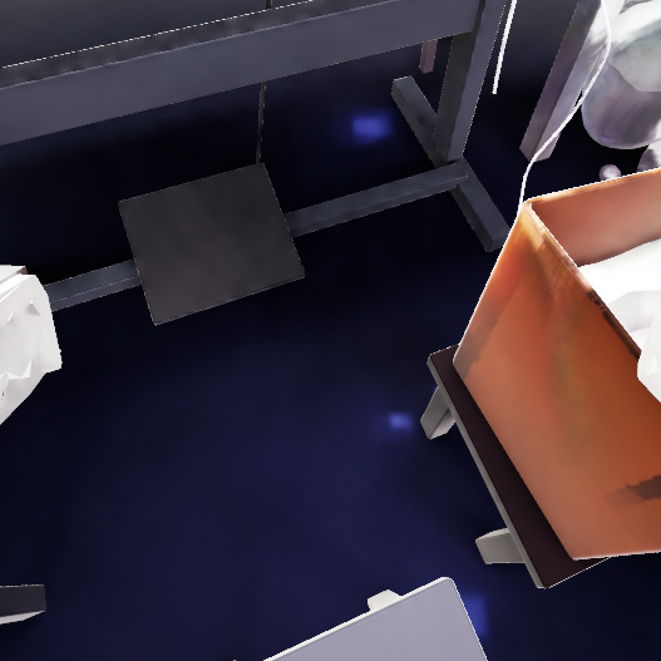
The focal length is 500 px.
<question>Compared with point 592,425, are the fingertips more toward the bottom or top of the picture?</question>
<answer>top</answer>
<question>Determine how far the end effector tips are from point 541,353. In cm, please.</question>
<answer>35.7</answer>
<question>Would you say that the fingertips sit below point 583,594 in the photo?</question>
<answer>no</answer>
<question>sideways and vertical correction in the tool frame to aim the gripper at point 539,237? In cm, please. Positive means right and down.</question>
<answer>(12.2, 6.9)</answer>
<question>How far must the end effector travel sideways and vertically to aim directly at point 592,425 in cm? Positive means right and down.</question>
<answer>(17.4, 20.4)</answer>
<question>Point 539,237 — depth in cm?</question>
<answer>33.8</answer>
